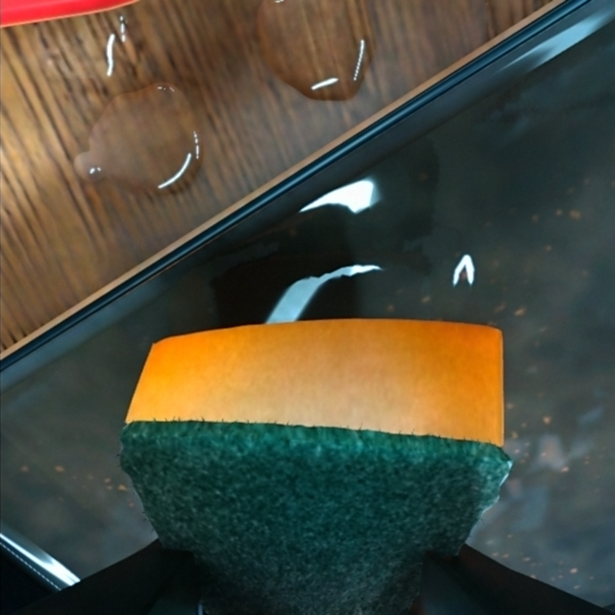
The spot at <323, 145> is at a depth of 4.5 inches.
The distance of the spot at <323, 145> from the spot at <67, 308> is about 2.8 inches.
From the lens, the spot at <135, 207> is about 4.7 inches away.
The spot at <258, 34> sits 4.1 inches from the camera.
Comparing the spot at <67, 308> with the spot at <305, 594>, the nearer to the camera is the spot at <305, 594>.
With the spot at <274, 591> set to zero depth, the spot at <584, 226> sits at 0.9 inches.
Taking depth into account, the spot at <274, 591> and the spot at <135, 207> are 3.2 inches apart.
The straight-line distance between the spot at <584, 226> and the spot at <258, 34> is 3.0 inches.
